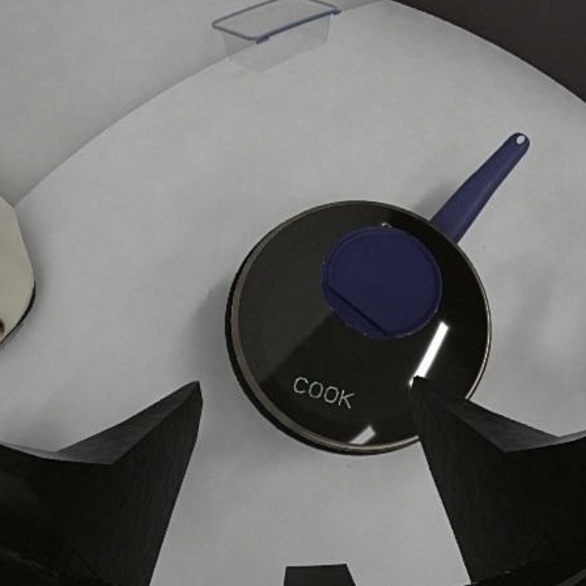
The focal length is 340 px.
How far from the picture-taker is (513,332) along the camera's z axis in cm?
27.2

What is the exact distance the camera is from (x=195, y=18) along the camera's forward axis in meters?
0.379

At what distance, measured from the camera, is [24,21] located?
212mm

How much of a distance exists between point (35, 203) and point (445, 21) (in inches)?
34.47

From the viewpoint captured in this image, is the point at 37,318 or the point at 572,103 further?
the point at 572,103

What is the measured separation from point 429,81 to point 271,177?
318 mm

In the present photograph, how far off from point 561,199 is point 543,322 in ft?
0.617

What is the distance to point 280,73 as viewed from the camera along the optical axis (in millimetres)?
441

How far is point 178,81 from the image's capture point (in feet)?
1.473

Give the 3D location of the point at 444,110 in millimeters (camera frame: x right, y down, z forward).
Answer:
(212, -253, 397)

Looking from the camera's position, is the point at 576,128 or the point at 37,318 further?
the point at 576,128

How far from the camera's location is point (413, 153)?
361 millimetres

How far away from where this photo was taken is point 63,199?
1.196 feet

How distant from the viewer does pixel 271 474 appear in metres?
0.239

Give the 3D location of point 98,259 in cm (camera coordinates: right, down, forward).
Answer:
(-20.8, -3.5, 32.3)

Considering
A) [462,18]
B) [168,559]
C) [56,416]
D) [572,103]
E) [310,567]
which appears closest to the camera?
[310,567]

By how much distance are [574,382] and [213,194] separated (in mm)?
423
